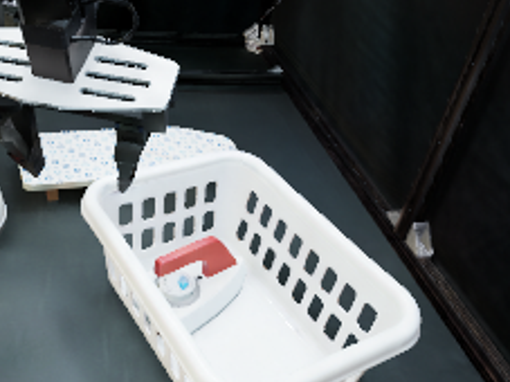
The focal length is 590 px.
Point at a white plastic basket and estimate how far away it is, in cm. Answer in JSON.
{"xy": [259, 360], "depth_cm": 54.5}
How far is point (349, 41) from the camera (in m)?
0.850
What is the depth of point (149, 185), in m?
0.582
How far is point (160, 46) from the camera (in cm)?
112.0
